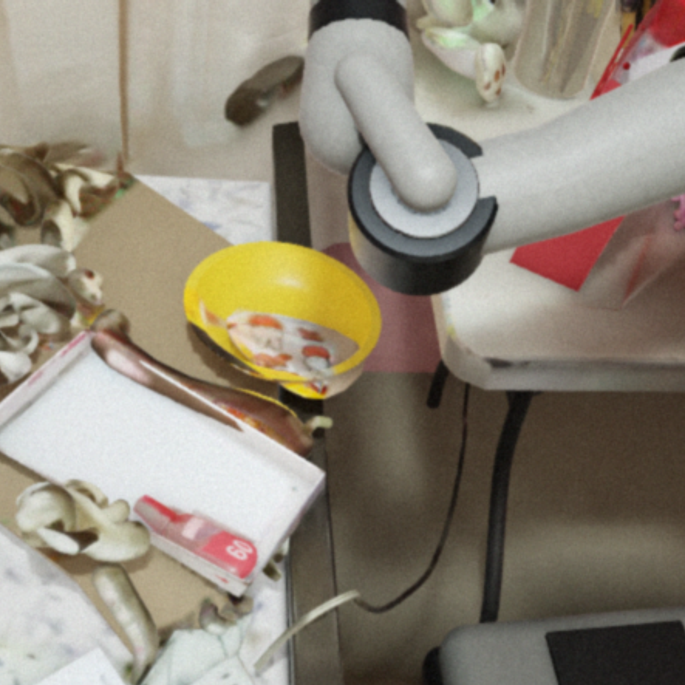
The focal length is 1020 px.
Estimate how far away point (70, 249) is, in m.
1.109
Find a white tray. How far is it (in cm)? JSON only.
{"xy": [260, 492], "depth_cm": 98.0}
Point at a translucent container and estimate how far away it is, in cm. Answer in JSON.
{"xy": [572, 25], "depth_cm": 116.2}
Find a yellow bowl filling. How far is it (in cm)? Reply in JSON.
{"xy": [300, 345], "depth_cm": 103.9}
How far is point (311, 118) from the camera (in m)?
0.602
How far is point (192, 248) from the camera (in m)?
1.182
